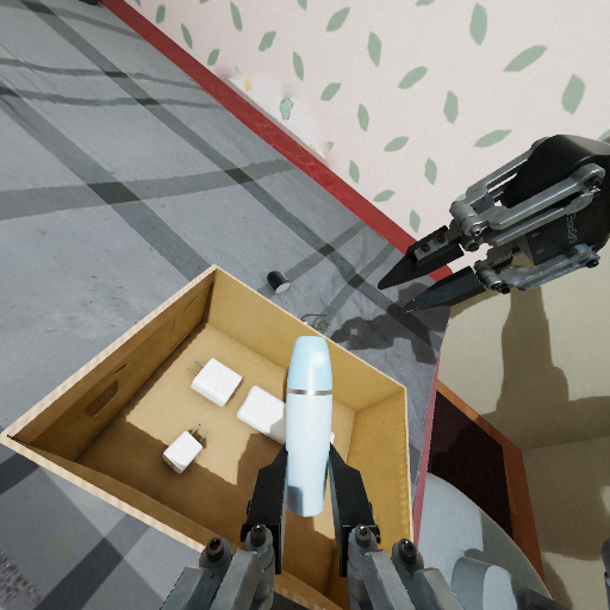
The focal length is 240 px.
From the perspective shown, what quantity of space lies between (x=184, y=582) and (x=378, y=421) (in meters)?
0.317

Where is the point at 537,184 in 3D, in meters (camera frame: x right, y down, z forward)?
(0.120, -0.062, 0.125)

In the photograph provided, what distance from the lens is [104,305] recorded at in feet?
1.057

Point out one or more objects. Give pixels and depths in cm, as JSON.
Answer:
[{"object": "white rectangular block", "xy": [268, 418], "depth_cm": 31.4}, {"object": "small white charger plug", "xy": [188, 446], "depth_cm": 25.2}, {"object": "cosmetic tube", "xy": [306, 467], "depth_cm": 12.1}, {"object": "large white charger plug", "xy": [213, 374], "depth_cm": 30.5}, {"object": "dark glossy rounded cap", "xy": [277, 281], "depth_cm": 46.3}]

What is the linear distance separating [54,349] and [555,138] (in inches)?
17.81

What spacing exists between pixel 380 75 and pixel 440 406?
1.366 m

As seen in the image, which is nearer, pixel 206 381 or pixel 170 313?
pixel 170 313

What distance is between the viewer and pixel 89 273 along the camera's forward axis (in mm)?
338

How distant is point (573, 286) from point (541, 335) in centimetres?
22.1

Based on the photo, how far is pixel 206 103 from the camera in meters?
0.810

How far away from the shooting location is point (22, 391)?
242 mm

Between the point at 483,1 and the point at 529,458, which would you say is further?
the point at 529,458

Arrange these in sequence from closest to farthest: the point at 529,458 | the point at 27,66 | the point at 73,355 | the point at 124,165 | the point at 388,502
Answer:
the point at 388,502 → the point at 73,355 → the point at 124,165 → the point at 27,66 → the point at 529,458

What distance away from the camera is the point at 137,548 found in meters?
0.216

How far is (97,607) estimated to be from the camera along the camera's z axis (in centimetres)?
19.1

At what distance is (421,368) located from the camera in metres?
0.539

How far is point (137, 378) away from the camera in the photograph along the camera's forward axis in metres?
0.264

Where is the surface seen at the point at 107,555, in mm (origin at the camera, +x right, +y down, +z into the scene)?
(-169, 215, 207)
